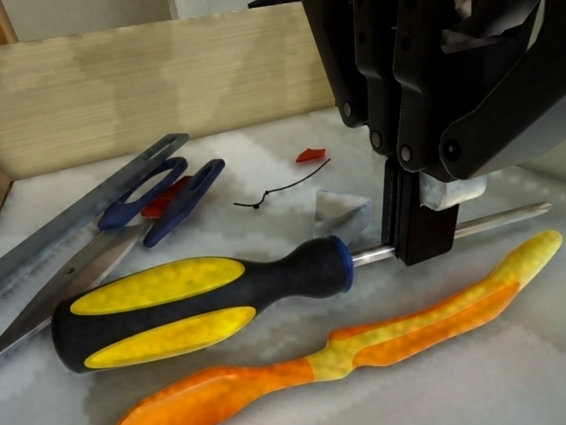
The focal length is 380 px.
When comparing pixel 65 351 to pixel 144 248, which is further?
pixel 144 248

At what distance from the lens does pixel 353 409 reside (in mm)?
103

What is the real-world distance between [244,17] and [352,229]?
0.815 feet

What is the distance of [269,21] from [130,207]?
229mm

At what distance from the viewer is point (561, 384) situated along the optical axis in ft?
0.340

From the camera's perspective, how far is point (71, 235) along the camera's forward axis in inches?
7.44

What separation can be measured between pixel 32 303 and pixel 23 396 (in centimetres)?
4.5

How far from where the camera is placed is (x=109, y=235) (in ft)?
0.628

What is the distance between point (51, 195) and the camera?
0.278 metres

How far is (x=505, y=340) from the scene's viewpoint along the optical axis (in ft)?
0.391

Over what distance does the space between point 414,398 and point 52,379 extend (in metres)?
0.118

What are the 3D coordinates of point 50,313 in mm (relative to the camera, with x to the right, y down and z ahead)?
(-91, 40, 144)

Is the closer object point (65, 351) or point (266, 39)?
point (65, 351)

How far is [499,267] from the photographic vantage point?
12.4 cm

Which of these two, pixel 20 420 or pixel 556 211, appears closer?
pixel 20 420

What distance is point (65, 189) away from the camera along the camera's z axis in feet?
0.934

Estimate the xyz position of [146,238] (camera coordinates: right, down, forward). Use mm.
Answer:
(-69, 14, 191)
